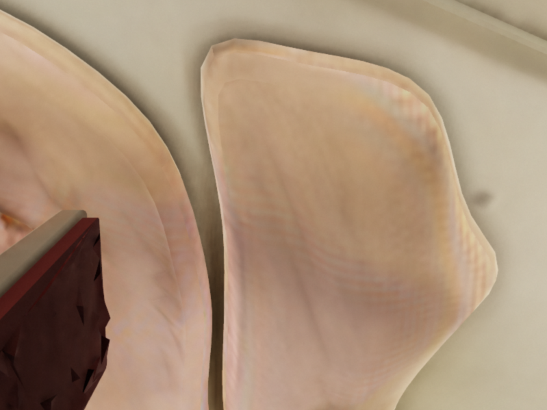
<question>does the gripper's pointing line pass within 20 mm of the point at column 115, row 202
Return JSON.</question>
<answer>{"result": false}</answer>
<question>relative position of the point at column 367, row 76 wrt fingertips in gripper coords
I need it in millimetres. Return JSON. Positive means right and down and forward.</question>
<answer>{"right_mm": 5, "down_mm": -26, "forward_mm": 32}</answer>
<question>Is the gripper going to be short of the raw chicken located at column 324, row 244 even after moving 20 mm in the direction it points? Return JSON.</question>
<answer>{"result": true}</answer>
